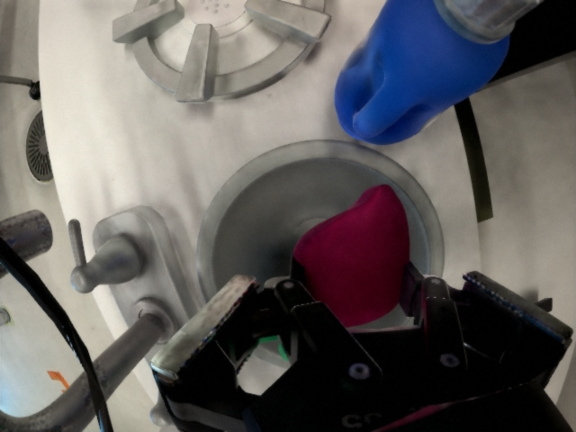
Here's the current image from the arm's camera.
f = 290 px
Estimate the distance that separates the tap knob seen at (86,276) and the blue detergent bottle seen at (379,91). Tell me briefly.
Looks like 155 mm.

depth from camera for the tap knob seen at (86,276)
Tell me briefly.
Around 121 mm.

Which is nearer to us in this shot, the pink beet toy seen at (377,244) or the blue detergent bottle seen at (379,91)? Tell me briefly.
The blue detergent bottle, it seems.

